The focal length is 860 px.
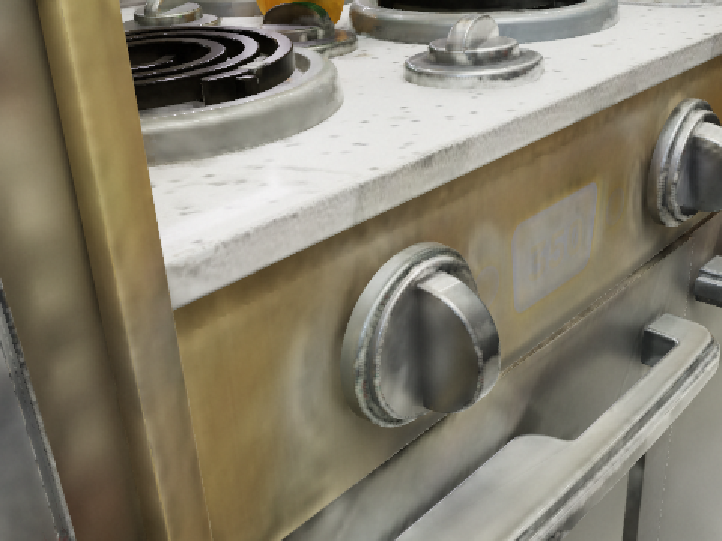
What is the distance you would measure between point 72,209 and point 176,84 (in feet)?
0.331

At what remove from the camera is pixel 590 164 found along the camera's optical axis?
327 mm

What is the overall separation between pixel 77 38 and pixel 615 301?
0.912ft

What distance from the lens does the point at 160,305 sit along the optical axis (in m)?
0.182

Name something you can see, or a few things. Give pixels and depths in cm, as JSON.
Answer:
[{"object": "hob knob", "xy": [462, 41], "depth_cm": 30.8}, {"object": "oven knob", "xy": [415, 371], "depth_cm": 24.9}]

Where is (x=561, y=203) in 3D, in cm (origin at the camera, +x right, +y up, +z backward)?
(7.4, 2.5, -31.8)

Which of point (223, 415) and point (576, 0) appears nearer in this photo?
point (223, 415)

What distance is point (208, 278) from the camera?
0.638ft

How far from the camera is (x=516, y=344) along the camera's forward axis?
32.0 cm

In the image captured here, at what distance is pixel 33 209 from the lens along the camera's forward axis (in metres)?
0.165

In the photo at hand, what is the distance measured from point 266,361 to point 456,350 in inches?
2.09

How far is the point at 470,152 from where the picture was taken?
10.20 inches

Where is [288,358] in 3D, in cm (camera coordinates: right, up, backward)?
(-1.9, -2.3, -22.6)

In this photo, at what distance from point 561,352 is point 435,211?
119 mm

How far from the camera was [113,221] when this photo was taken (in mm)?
169

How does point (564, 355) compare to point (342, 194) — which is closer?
point (342, 194)

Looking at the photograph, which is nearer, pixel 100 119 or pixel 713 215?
pixel 100 119

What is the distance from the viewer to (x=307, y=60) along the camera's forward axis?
30.7 centimetres
